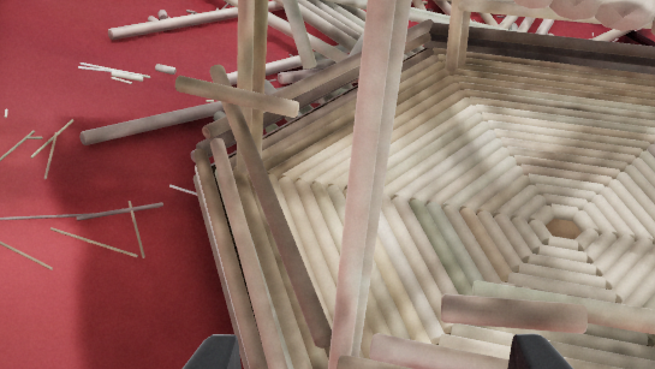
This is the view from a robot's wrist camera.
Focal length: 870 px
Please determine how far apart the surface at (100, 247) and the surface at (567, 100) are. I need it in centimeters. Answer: approx. 17.3 cm
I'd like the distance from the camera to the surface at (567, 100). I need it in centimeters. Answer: approx. 31.9 cm
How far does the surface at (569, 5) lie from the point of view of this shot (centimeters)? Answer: approx. 9.7 cm
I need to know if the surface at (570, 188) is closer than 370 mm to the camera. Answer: yes
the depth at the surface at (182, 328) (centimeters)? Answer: approx. 24.1 cm
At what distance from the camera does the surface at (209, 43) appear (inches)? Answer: approx. 15.3 in
